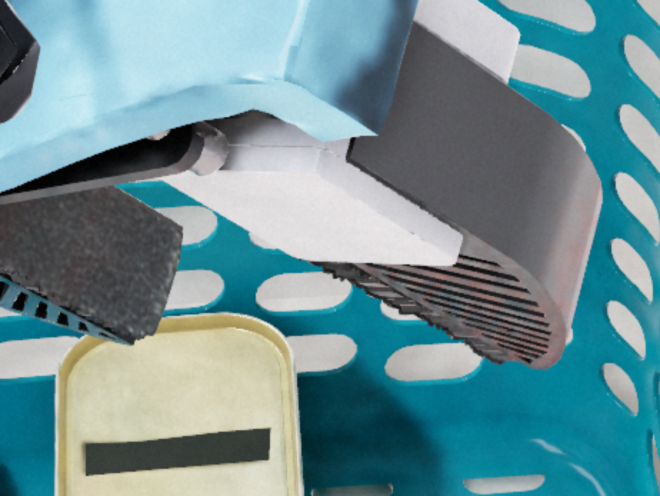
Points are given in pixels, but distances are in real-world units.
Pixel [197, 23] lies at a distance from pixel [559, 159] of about 7cm.
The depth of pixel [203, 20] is 45cm.
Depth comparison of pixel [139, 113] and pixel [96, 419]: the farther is pixel [96, 419].
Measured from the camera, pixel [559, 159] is 49cm away.
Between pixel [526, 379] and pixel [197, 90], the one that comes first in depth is pixel [197, 90].
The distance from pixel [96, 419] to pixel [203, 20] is 37cm.
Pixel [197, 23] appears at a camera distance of 45cm.
